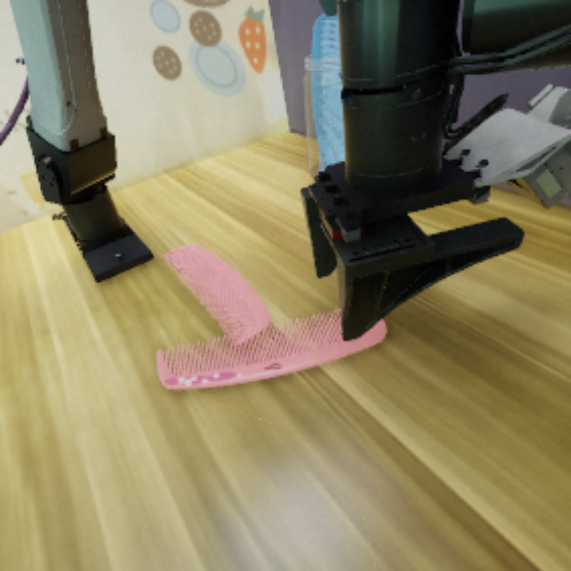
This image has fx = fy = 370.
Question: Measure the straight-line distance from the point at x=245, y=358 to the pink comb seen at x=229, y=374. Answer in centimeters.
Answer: 2.0

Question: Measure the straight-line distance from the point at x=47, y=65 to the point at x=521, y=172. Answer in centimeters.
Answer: 38.2

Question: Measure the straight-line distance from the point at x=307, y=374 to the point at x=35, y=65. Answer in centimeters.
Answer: 36.8

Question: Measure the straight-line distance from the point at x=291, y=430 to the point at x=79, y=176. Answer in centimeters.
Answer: 35.8

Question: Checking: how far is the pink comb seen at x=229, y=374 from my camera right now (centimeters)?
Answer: 28.6

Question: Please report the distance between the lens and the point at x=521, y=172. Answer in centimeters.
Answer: 23.0

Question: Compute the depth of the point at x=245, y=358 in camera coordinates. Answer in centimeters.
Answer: 29.9

